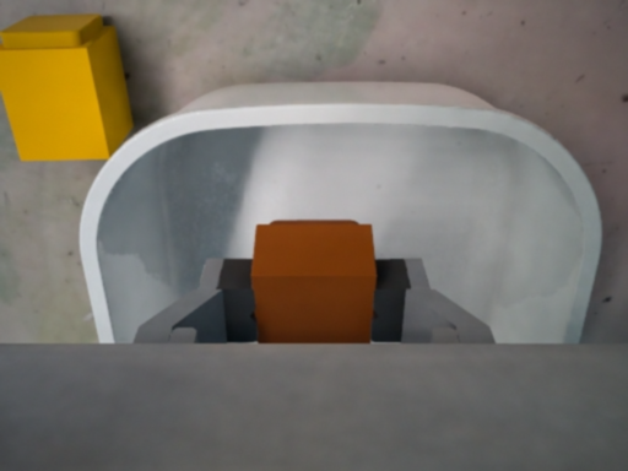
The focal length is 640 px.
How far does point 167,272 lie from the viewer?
26.9cm

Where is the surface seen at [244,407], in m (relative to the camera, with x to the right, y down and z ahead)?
(-0.013, 0.031, 0.116)

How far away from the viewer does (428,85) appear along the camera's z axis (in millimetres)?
221

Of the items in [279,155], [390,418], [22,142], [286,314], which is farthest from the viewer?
[279,155]

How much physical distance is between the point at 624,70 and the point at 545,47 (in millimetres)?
32

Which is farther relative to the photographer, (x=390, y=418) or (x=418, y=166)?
(x=418, y=166)

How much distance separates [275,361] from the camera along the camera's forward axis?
0.126m

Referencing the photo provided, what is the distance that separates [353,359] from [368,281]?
0.125 ft

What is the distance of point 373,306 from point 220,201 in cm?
11.5

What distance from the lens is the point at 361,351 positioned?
12.9 centimetres

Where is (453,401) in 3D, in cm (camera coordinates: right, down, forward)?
(2.6, 3.0, 11.7)

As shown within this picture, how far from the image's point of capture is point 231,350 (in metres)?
0.130

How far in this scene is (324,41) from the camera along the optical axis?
0.230 m

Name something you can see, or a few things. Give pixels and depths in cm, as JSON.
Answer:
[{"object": "yellow toy brick", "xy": [79, 86], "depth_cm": 20.8}]

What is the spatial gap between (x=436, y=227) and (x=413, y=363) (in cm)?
14.8

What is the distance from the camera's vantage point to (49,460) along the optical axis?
0.106 meters

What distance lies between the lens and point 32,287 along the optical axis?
0.288m

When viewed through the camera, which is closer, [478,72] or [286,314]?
[286,314]
